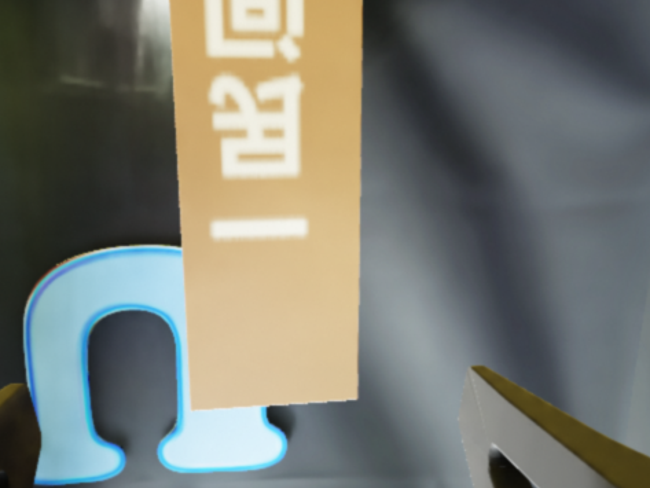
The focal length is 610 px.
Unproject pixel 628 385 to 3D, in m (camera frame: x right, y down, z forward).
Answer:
(0.415, 0.194, 0.844)

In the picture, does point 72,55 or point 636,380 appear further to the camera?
point 636,380

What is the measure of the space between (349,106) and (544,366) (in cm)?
76.8

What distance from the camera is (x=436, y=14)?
729mm

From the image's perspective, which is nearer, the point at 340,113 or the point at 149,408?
the point at 340,113

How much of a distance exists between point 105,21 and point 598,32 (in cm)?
57.6

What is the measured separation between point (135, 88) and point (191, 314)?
0.62 metres

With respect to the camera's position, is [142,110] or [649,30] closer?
[142,110]

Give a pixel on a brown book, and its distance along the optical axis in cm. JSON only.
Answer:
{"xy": [263, 314], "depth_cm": 14.0}

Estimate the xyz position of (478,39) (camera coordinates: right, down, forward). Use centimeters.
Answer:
(18.1, -24.2, 73.9)

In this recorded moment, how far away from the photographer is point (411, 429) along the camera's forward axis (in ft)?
2.65

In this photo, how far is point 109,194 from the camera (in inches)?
28.00

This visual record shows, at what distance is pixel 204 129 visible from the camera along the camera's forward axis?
0.13 meters

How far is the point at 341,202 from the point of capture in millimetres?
139

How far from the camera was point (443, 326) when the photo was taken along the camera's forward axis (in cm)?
78.9

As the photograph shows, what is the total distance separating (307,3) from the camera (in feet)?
0.43

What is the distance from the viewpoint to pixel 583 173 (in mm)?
782
